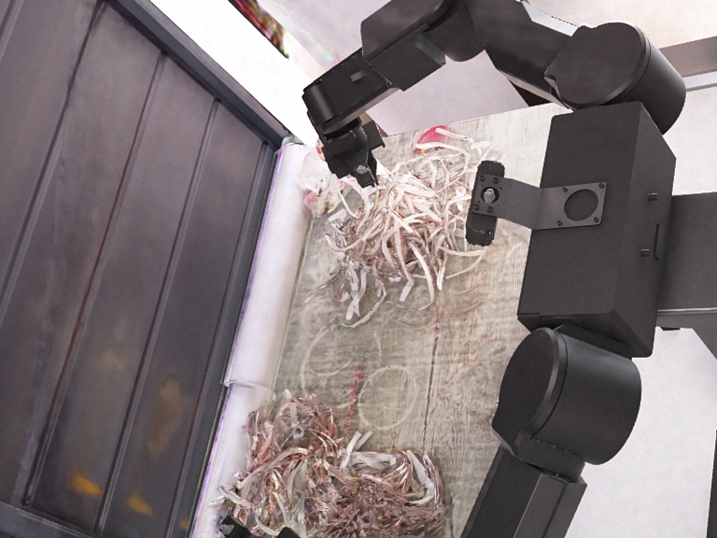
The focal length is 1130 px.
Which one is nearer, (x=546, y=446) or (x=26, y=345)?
(x=546, y=446)

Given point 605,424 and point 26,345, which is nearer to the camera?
point 605,424

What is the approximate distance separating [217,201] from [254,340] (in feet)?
0.896

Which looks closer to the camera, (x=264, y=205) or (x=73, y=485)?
(x=73, y=485)

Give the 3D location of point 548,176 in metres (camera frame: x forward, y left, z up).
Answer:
(1.277, -0.215, 0.105)

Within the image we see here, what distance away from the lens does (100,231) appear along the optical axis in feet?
6.125

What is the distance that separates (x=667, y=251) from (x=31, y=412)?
38.50 inches

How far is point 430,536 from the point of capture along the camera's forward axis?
1777mm

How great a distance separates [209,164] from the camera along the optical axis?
2.113 meters

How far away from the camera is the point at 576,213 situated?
1.232m

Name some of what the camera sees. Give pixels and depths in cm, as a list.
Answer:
- white roll [260, 365]: 205.6 cm

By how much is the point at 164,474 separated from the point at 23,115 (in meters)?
0.646

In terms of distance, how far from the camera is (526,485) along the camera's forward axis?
1170 millimetres

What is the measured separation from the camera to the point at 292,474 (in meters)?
1.844

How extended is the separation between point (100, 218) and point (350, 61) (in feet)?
1.648

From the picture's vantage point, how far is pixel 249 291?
2.128 meters

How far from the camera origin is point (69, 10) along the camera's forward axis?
186.0 centimetres

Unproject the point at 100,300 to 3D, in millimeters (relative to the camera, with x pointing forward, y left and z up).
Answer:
(1851, 423, -51)
